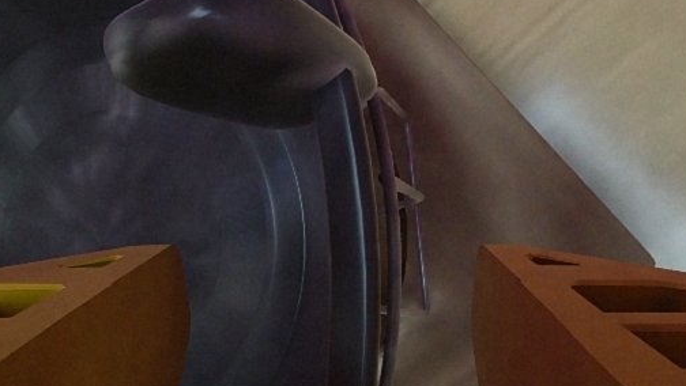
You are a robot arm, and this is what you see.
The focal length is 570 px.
Prompt: Estimate the true distance between point x=17, y=71 and the wire stand at pixel x=384, y=154.
Response: About 163 mm.

Prompt: Please tell me the depth of the wire stand at pixel x=384, y=154 as seen from the camera.
Response: About 92 mm.

Prompt: distance from camera to point x=17, y=71?
Response: About 199 mm.

